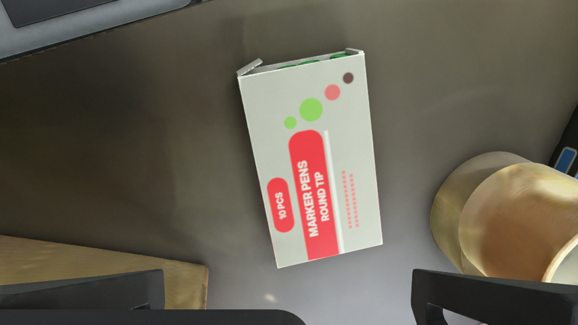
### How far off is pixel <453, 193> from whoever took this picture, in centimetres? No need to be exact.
30 centimetres

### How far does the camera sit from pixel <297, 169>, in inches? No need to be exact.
10 inches

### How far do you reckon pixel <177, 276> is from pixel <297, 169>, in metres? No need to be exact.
0.12 metres

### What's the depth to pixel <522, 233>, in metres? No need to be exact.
0.23 metres

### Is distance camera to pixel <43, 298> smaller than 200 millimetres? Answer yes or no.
yes

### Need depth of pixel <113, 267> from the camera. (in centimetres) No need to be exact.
28 centimetres

